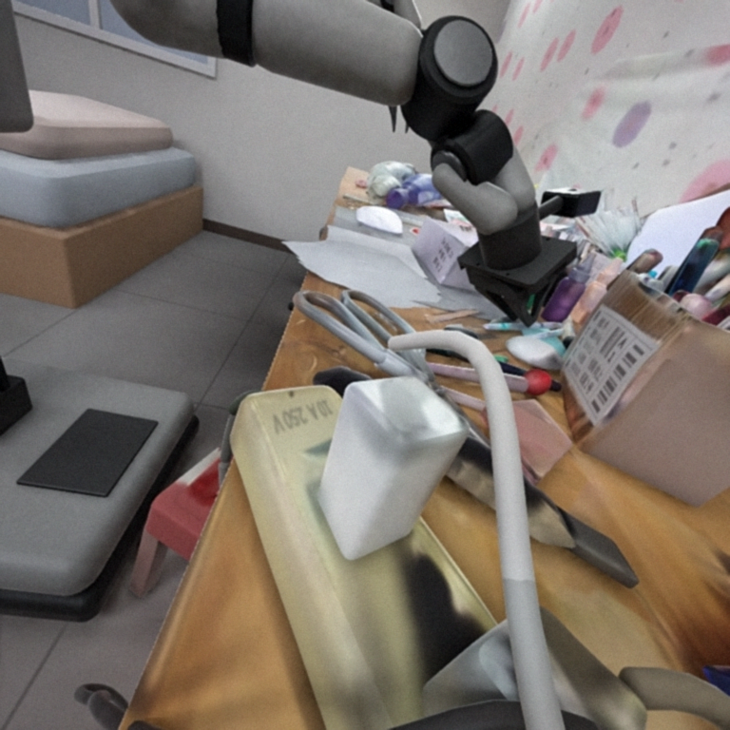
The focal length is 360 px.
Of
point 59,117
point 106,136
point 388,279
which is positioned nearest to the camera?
point 388,279

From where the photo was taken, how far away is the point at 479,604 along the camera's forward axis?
12.3 centimetres

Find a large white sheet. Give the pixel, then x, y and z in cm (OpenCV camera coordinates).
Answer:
[386,283], at (2.6, -9.9, 43.7)

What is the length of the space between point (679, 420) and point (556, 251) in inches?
7.26

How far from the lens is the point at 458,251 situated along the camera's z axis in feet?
1.587

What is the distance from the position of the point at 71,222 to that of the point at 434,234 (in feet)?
4.664

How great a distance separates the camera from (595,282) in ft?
1.703

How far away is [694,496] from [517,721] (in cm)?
26.6

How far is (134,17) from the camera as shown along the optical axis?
0.243 m

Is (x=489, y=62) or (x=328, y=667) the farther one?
(x=489, y=62)

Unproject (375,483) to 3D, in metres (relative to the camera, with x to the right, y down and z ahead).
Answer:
(0.003, 0.034, 0.102)

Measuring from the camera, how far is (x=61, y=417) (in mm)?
758

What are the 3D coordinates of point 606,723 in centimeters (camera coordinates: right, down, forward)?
(4.9, 7.3, 7.3)

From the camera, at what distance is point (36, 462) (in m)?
0.660

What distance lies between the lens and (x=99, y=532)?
23.86 inches

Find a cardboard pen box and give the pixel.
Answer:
[674,376]

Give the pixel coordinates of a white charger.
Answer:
(360,482)

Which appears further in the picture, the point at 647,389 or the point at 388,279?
the point at 388,279

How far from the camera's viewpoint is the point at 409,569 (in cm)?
12.6

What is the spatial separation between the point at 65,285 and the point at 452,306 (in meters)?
1.525
